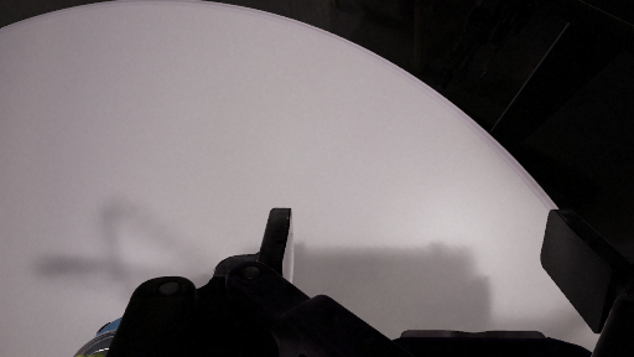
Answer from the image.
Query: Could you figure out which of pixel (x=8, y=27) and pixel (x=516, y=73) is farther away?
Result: pixel (x=516, y=73)
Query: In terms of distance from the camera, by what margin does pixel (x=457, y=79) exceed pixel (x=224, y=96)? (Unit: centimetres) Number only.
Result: 103.5
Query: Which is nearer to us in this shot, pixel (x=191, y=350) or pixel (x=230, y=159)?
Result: pixel (x=191, y=350)
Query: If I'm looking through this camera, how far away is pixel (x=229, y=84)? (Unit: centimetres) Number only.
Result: 41.6
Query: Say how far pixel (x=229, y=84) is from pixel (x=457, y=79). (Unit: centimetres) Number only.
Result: 117.4
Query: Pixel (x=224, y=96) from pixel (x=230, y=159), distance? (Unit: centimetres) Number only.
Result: 5.7
